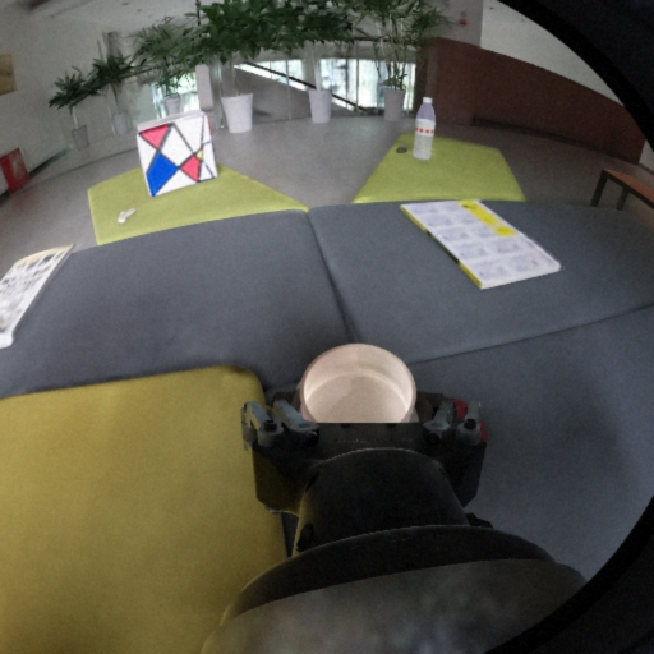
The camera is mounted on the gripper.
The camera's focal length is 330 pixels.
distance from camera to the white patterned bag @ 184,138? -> About 74.4 cm.
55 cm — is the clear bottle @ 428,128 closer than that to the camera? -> No.
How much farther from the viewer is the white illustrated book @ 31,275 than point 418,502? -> About 50.0 cm.
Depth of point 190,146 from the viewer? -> About 76.7 cm.
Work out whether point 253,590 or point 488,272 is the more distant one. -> Point 488,272.
